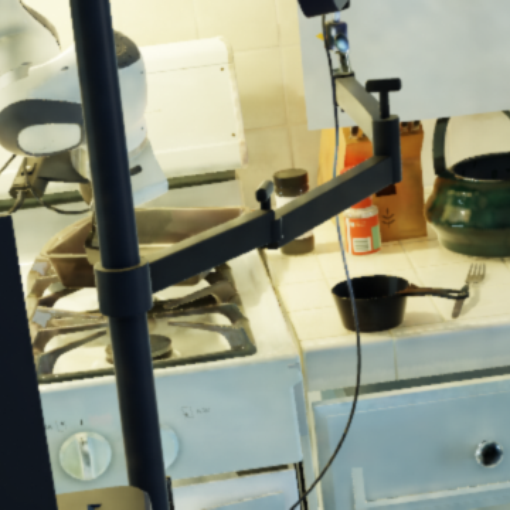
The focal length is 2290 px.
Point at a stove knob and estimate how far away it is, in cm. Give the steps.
Position in the image: (85, 446)
Opposite edges: (59, 456), (110, 456)
Span in the image = 110 - 59 = 51 px
Actual span ≈ 5.6 cm
Distance from the camera = focal length * actual span / span in the image = 2290 * 5.6 / 51 = 251.5 cm
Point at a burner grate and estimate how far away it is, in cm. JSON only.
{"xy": [241, 337], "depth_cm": 260.9}
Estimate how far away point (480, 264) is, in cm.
281.5
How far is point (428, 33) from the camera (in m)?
2.803
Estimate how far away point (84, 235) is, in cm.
292.8
